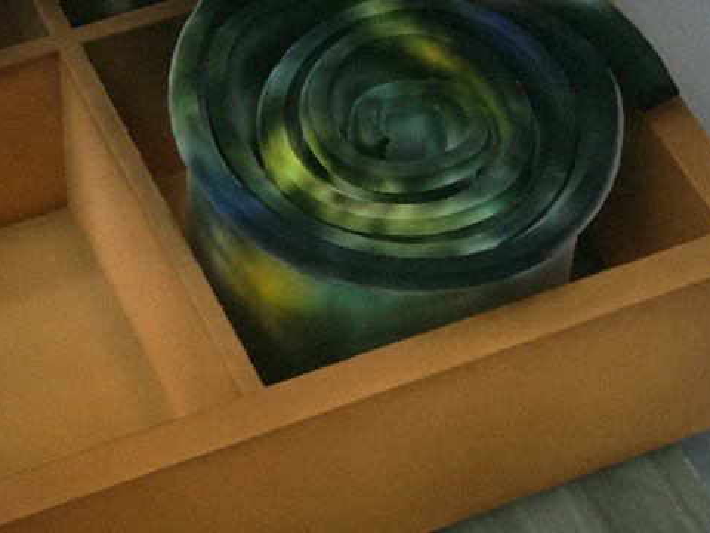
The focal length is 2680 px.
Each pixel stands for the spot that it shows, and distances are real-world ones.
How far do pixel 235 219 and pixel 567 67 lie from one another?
0.066m

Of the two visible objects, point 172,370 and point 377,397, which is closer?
point 377,397

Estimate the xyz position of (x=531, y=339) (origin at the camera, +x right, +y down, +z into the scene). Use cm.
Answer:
(2.7, 1.1, 41.6)

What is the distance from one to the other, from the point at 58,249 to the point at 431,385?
0.094 metres

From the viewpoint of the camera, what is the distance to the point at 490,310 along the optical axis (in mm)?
429

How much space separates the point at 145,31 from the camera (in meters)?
0.458

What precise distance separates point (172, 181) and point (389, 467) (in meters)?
0.088

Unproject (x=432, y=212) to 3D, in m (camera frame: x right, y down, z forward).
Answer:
(0.012, -0.008, 0.420)

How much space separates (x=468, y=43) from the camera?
1.444ft

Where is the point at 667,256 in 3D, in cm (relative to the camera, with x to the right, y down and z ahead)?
(5.0, -0.2, 42.8)

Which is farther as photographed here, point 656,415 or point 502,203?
point 656,415

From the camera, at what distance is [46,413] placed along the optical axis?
1.494ft

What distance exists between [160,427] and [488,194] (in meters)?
0.065

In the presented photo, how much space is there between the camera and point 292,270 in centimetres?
42.2

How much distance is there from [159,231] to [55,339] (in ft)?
0.152

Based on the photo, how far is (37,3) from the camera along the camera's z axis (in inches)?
18.02

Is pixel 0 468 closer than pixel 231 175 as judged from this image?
No

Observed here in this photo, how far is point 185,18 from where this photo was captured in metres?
0.459

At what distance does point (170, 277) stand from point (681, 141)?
8.8 centimetres

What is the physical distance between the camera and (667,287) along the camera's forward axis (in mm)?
424

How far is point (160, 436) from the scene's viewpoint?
0.401 meters
